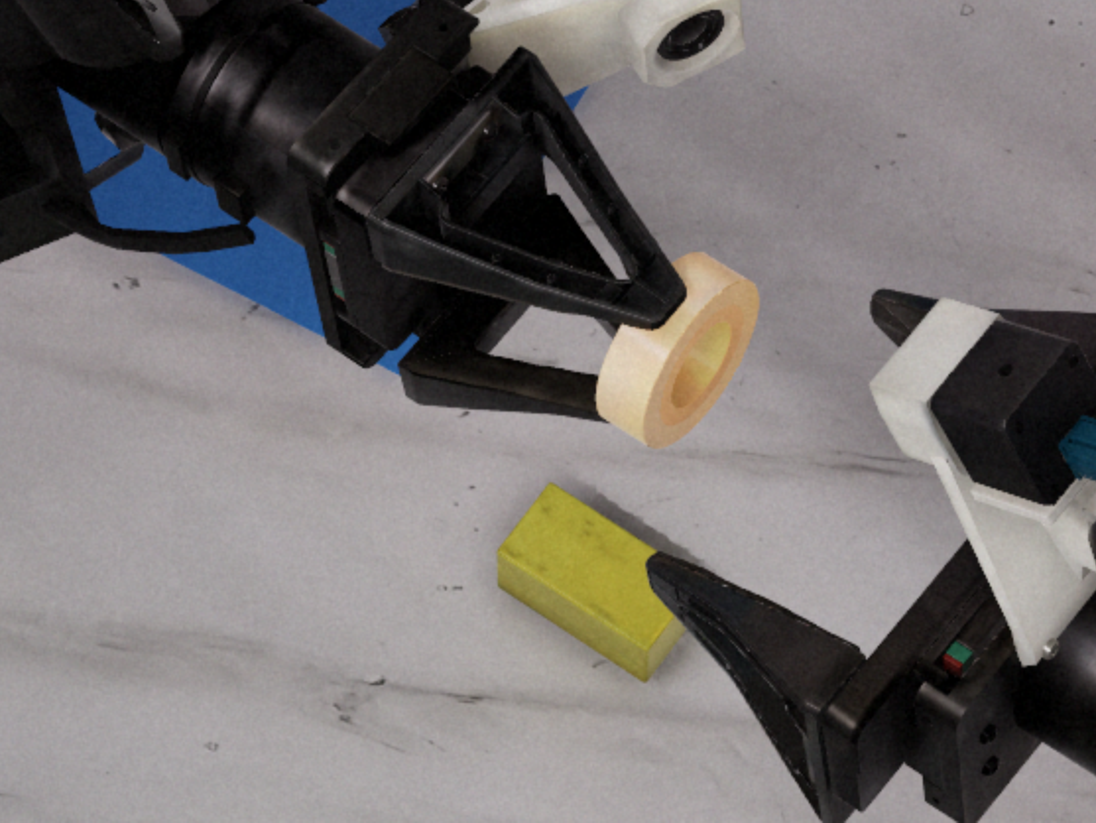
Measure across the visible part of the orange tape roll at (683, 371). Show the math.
Actual span ≈ 5.1 cm
Edge pixels: (625, 432), (728, 267)
Span in the image = √((728 - 625)² + (432 - 267)²) = 195 px
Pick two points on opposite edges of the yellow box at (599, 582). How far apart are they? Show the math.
Actual span ≈ 6.2 cm
Edge pixels: (515, 527), (680, 636)
Span in the image = √((680 - 515)² + (636 - 527)²) = 198 px
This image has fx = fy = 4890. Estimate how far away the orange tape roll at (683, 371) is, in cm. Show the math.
Depth = focal length × actual span / span in the image = 4890 × 5.1 / 195 = 127.9 cm
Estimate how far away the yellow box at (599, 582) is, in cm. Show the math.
Depth = focal length × actual span / span in the image = 4890 × 6.2 / 198 = 153.1 cm
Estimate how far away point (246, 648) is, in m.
1.541
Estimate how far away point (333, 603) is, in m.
1.548
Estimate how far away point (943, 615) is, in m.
1.213
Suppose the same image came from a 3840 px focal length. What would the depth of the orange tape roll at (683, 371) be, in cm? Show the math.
Depth = focal length × actual span / span in the image = 3840 × 5.1 / 195 = 100.4 cm
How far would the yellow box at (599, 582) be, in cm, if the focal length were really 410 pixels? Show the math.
Depth = focal length × actual span / span in the image = 410 × 6.2 / 198 = 12.8 cm
